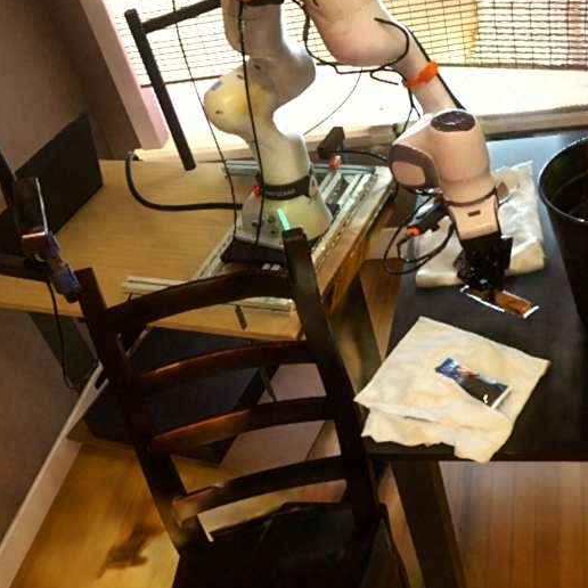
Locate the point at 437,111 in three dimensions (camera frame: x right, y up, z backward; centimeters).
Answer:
(24.5, 31.2, -144.6)

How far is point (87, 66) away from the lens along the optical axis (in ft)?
9.203

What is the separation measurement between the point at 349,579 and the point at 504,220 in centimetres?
78.1

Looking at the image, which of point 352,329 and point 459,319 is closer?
point 459,319

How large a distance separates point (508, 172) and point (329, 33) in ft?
2.142

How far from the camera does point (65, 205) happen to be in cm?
221.8

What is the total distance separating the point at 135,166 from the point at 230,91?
856 mm

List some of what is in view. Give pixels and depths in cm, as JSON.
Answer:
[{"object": "white cloth", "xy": [419, 414], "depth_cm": 135.8}, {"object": "brown wrapped bar", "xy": [522, 311], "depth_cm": 146.0}, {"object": "blue wrapped bar", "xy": [473, 378], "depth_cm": 139.0}]

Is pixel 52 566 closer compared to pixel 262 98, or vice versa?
pixel 262 98

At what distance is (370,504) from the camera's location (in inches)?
63.65

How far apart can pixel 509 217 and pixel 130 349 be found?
5.427 feet

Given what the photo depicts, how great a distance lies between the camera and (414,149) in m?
1.381

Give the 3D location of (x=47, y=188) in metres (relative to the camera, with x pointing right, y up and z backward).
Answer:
(-0.604, 0.258, -2.128)

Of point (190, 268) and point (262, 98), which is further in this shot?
point (190, 268)

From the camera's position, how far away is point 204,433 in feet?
5.202

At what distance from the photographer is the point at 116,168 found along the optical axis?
2418 mm

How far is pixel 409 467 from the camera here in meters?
1.481

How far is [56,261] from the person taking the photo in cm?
118.6
